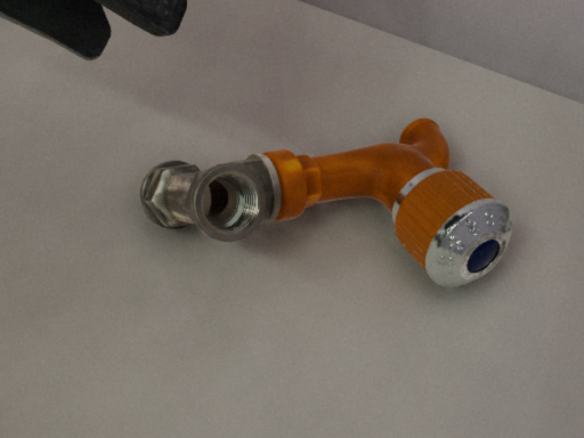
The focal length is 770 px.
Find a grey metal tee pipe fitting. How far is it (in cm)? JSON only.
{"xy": [229, 217], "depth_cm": 26.6}
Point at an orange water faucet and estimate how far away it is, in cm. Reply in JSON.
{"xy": [447, 232], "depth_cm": 27.2}
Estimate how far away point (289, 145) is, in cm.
34.7
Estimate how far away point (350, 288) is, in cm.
29.0
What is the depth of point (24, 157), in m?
0.315
